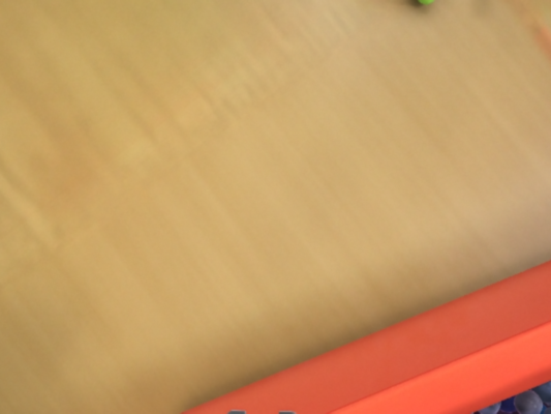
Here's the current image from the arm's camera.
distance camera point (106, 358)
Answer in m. 0.192 m
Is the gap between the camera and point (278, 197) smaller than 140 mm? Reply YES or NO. NO
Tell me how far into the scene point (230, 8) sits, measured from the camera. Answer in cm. 19.5 cm
